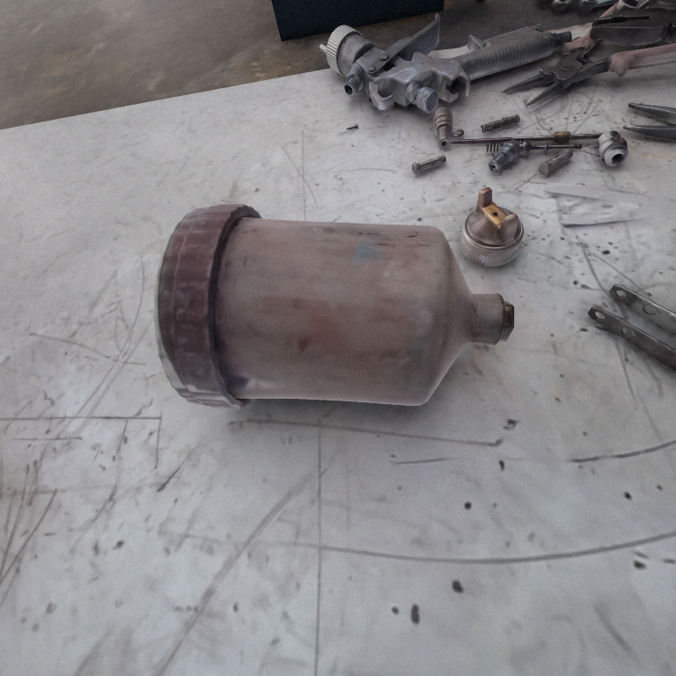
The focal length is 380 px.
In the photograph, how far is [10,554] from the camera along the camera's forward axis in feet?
0.643

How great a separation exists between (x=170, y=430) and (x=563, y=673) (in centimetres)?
20.8

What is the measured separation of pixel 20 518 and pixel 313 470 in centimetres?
16.2

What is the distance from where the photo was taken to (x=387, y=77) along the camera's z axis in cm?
31.3

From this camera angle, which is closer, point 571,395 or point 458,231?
point 571,395

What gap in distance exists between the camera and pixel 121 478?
0.207 m

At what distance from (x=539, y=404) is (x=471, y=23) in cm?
40.8

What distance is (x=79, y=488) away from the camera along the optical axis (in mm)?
208

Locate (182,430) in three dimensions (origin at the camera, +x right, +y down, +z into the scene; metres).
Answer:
(-0.088, 0.052, 0.215)

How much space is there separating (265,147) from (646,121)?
0.294 m

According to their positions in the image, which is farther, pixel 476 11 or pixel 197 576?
pixel 476 11

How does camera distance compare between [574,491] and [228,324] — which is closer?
[228,324]

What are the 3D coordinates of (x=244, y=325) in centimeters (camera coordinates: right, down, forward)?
(-3.6, -0.5, 14.5)

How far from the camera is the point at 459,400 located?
0.652 feet

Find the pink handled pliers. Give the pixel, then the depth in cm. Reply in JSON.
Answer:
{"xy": [572, 63], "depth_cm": 30.5}

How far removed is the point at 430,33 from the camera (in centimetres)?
33.3

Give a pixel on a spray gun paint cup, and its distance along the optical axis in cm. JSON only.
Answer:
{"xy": [351, 279], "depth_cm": 14.2}

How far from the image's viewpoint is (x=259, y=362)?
0.150 metres

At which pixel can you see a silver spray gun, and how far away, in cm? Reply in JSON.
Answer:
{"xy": [381, 82], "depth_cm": 31.5}

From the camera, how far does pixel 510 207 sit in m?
0.257
